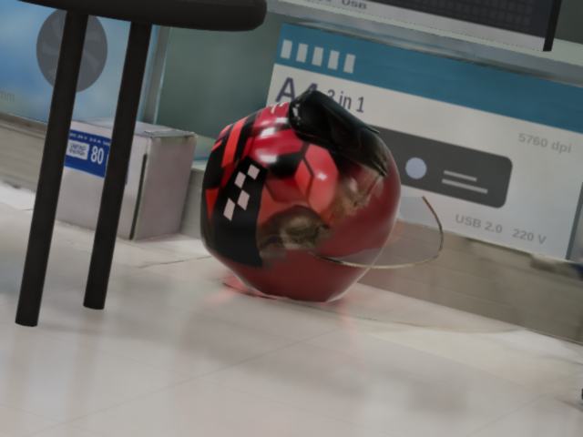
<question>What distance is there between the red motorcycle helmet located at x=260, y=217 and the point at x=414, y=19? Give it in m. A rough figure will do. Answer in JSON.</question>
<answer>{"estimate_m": 0.5}</answer>
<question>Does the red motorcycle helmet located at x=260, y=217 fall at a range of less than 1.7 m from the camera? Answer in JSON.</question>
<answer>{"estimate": false}</answer>
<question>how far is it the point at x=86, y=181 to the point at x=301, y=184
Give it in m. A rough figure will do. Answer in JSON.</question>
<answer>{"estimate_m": 0.4}</answer>
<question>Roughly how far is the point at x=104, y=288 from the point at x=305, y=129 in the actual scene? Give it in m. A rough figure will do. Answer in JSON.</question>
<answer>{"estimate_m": 0.4}</answer>
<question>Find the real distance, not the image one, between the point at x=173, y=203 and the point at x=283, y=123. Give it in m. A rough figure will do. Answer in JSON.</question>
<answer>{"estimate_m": 0.3}</answer>
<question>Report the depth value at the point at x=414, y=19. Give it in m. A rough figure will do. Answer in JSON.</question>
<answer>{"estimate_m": 3.1}</answer>
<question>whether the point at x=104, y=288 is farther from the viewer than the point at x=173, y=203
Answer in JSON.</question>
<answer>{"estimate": false}</answer>
